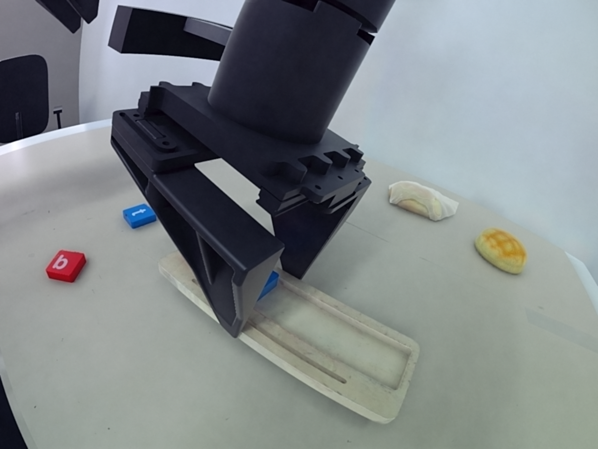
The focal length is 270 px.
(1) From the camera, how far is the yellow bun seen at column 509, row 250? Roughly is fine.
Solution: 13 inches.
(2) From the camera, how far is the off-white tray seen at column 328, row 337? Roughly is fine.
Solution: 6 inches.
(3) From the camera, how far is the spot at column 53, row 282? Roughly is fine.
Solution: 7 inches.
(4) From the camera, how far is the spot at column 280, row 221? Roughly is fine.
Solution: 7 inches.
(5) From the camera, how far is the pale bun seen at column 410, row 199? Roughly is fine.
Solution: 17 inches.
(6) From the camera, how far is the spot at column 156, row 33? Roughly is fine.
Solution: 4 inches.
